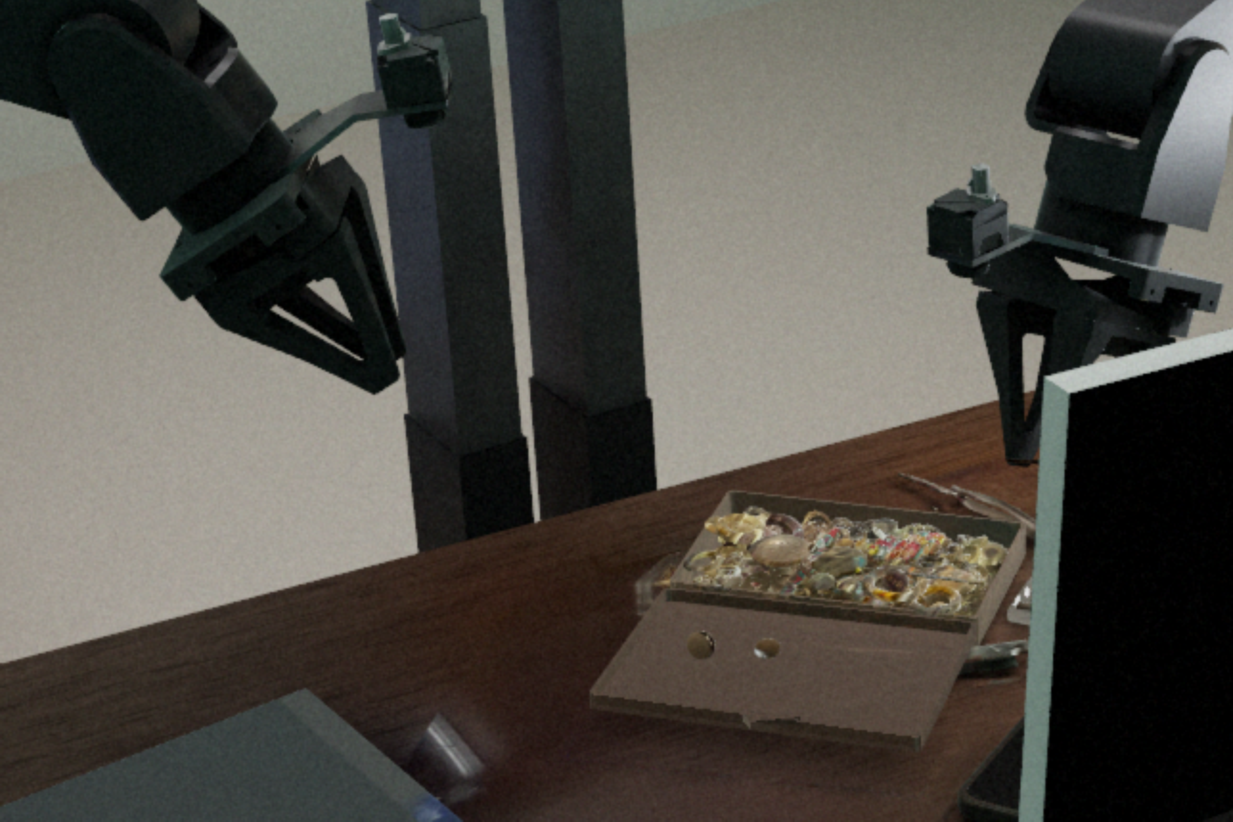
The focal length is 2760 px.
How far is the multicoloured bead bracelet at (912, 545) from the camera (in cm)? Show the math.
Actual size ≈ 3.8 cm
Edge pixels: (867, 550), (951, 541)
Apparent size = √((951 - 867)² + (550 - 541)²) = 84 px
Distance from the camera = focal length × actual size / apparent size = 2760 × 3.8 / 84 = 124.9 cm
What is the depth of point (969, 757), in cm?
112.6
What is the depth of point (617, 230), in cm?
177.1
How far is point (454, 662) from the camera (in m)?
1.208
